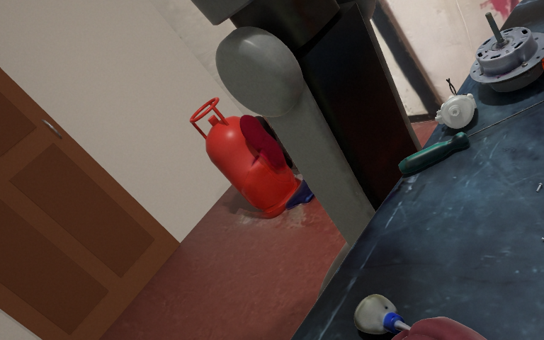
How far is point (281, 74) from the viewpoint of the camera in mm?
595

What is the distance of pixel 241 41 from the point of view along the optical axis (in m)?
0.60

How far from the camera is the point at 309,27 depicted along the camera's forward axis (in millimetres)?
631

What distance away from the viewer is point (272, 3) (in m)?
0.61

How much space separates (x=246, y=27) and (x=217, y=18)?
0.07 m

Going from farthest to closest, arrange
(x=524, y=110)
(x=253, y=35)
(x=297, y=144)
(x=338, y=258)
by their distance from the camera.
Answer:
(x=338, y=258)
(x=297, y=144)
(x=253, y=35)
(x=524, y=110)

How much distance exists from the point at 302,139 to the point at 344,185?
112 mm

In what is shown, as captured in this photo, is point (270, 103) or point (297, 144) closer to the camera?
point (270, 103)

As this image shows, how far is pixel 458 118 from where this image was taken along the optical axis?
0.56 metres

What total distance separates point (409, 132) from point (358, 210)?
18.1cm

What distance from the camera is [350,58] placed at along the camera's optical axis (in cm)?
68.5

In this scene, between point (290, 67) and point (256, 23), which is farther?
point (256, 23)

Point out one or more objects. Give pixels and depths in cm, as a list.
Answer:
- white gearbox [452, 111]: 55.8 cm
- grey fan motor [505, 72]: 54.8 cm

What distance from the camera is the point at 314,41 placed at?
644 millimetres

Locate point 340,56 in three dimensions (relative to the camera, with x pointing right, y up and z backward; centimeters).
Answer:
(10.5, 17.5, -66.9)

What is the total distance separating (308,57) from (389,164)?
0.908 ft

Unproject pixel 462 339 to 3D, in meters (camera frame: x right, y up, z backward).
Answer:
(0.129, -0.115, -0.294)

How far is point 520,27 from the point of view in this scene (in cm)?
55.7
